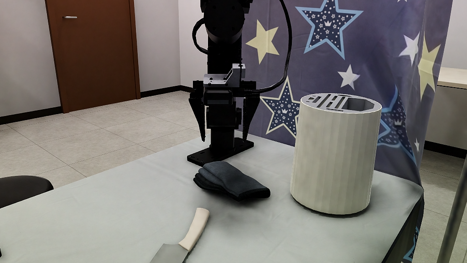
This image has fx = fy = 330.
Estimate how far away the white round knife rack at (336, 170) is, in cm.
63.6
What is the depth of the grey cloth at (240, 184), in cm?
72.9
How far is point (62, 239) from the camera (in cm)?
53.9
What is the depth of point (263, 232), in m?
0.57
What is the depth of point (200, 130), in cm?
55.3
